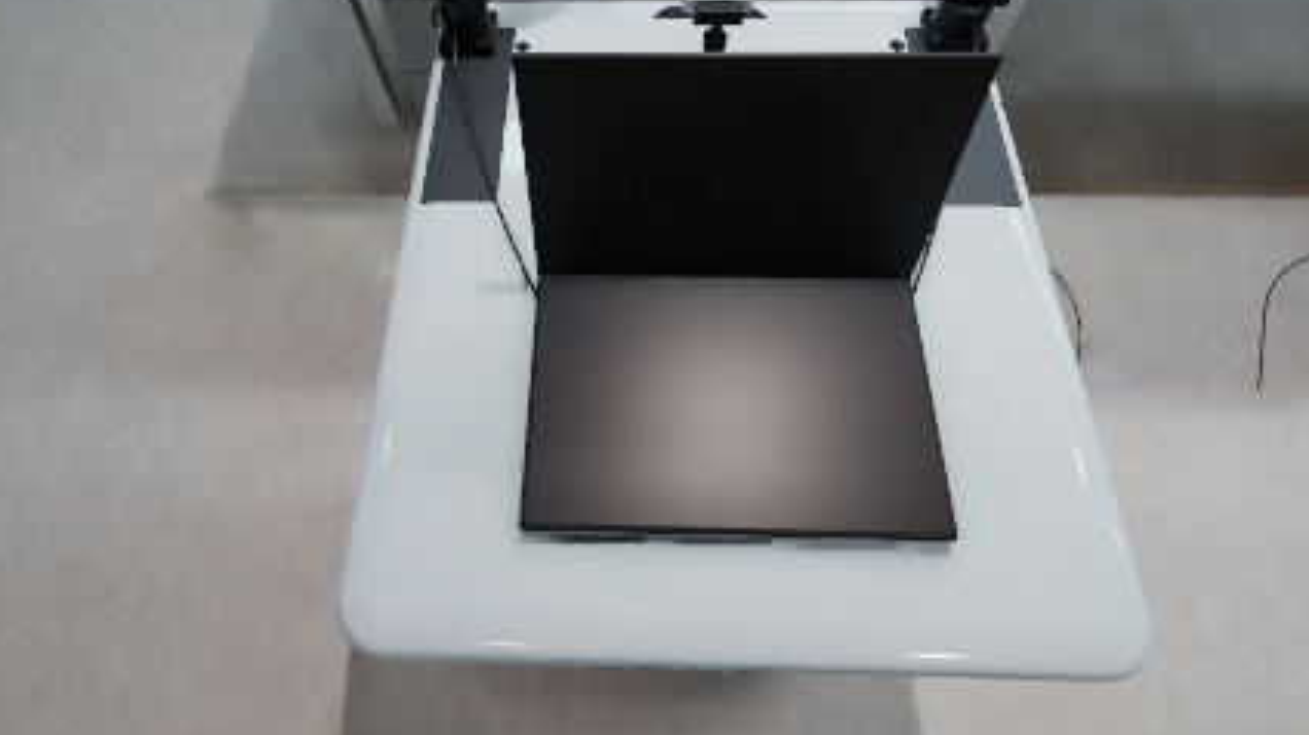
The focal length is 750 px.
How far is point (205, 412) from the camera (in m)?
1.552
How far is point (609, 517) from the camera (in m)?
0.659
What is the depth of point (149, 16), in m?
2.115
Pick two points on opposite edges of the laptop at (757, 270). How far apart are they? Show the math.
Real size: about 40.5 cm
Endpoints: (757, 52), (757, 537)
Apparent size = 537 - 52 = 485 px
